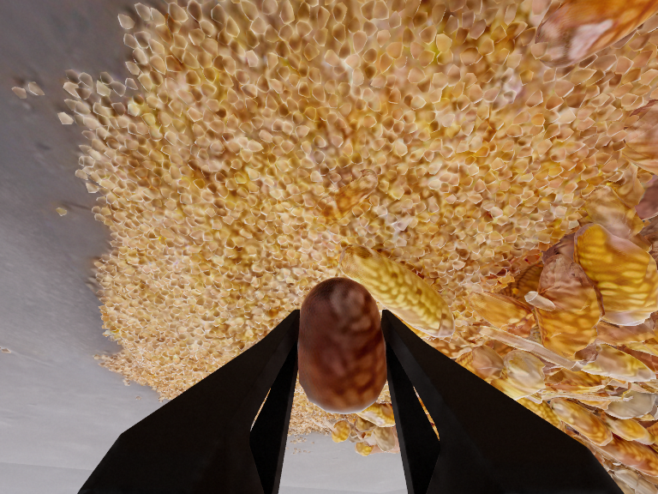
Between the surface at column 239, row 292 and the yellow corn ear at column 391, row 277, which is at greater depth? surface at column 239, row 292
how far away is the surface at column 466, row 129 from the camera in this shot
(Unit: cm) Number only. 13
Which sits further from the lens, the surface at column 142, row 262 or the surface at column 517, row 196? surface at column 142, row 262
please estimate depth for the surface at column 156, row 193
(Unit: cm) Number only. 16
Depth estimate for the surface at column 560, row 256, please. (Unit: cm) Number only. 16
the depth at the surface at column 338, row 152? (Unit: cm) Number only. 14
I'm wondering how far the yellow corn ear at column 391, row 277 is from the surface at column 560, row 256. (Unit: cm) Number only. 12
